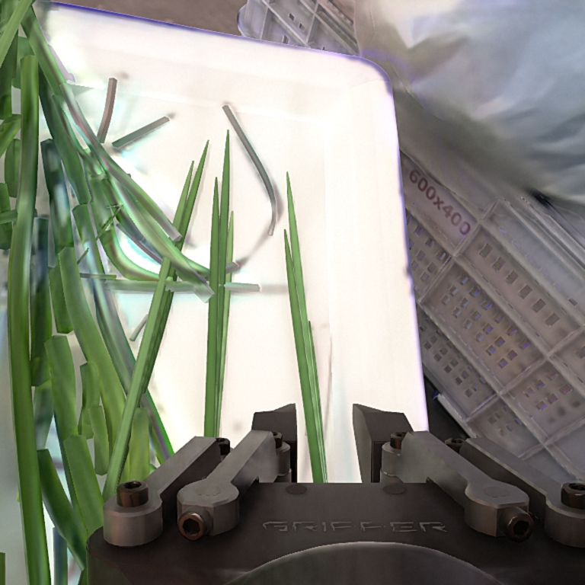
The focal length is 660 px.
In this picture, how far from the camera is the point at 471,281?
[A] 0.608 m
[B] 0.346 m
Answer: A
camera to the point at 49,551 distance pls
[A] 0.233 m
[B] 0.401 m
[C] 0.688 m
Answer: A
Camera-to-long green leaf at 295,273 range?
[A] 0.314 m
[B] 0.455 m
[C] 0.149 m
[D] 0.216 m
Answer: A
Is the point at 544,117 nearer than 0.2 m to the camera or not?
[A] No
[B] Yes
Answer: A
Quick one: depth of the point at 40,29?
[A] 0.703 m
[B] 0.331 m
Answer: B
Judging from the image, how far is the point at 428,245 from the long green leaf at 295,273?
[A] 0.239 m
[B] 0.378 m
[C] 0.598 m
Answer: B
